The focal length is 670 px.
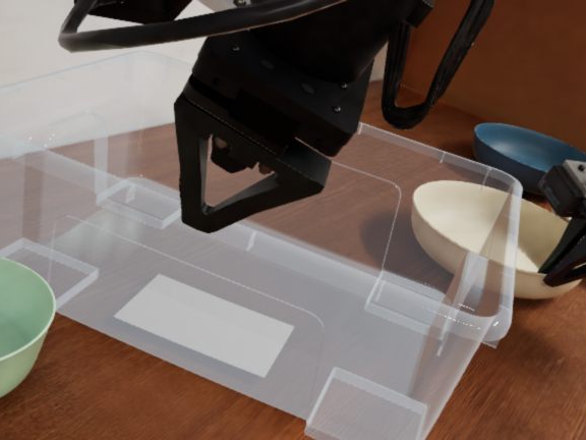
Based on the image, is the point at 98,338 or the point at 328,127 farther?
the point at 98,338

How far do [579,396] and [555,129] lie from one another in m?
0.780

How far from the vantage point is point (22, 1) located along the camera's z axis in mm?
628

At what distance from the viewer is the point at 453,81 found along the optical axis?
1.306 m

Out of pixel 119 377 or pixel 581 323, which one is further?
pixel 581 323

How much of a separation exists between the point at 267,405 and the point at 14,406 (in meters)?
0.160

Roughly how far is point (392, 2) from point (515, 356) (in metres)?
0.424

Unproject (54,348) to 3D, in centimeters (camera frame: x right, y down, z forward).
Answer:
(-16.4, 8.8, 46.2)

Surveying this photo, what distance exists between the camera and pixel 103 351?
0.471 meters

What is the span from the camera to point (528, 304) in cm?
67.4

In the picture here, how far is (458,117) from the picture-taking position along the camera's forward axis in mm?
1245

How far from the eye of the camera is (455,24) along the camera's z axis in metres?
1.271

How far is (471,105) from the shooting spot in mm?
1299

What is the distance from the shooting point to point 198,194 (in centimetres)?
30.4

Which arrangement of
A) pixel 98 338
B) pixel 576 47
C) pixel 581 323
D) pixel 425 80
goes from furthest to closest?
1. pixel 425 80
2. pixel 576 47
3. pixel 581 323
4. pixel 98 338

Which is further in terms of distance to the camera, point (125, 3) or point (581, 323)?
point (581, 323)

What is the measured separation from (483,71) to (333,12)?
1099mm

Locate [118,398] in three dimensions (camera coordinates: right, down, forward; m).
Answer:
(-0.113, 0.116, 0.435)

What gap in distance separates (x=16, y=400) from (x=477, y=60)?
108.2 cm

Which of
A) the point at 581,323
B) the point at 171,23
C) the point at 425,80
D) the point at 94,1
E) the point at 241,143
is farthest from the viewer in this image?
the point at 425,80

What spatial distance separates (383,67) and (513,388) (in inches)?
36.36

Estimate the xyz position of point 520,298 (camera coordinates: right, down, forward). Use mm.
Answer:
(233, 81, 679)

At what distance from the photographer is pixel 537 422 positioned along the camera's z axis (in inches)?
20.14
